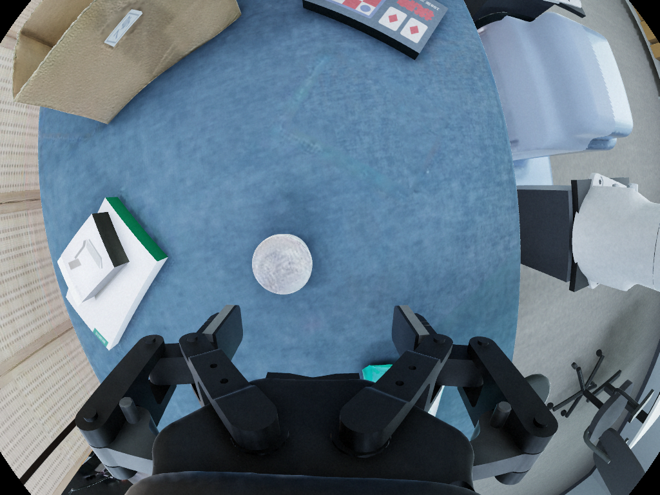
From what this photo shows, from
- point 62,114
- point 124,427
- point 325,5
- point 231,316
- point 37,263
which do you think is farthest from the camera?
point 37,263

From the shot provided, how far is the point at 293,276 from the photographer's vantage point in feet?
0.80

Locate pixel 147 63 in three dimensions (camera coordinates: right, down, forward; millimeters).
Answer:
(-205, -207, 200)

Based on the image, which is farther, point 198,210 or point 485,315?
point 485,315

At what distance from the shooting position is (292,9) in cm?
22.4

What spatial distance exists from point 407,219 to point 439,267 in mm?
68

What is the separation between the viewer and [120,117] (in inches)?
9.47

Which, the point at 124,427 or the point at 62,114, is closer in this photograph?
the point at 124,427

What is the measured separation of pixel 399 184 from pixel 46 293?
113.6 cm

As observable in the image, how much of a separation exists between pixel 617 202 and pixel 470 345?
361 millimetres

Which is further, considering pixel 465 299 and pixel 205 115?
pixel 465 299

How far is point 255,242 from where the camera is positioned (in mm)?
275

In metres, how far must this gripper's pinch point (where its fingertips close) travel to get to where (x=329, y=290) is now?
0.14

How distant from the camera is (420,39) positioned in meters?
0.22

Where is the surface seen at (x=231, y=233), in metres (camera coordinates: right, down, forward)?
(-0.105, -0.015, 0.273)

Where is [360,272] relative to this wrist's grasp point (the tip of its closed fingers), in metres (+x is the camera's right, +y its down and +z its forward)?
(0.040, -0.013, 0.135)

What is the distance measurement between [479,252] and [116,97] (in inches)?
18.67

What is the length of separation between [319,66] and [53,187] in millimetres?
433

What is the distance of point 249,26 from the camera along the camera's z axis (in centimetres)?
22.7

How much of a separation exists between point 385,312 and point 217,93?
311mm

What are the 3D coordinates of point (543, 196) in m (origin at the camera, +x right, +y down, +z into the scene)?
(0.343, -0.082, 0.328)

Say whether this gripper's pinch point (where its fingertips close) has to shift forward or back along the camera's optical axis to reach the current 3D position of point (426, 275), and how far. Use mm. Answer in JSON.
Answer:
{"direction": "forward", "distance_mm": 138}

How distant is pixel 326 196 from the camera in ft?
0.88

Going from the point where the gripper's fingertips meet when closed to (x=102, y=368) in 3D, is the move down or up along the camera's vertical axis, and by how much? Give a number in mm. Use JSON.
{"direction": "down", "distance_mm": 167}

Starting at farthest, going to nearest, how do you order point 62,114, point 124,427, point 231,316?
1. point 62,114
2. point 231,316
3. point 124,427

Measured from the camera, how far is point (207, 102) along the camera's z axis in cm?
24.5

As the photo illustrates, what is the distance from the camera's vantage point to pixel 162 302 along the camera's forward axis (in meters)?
0.29
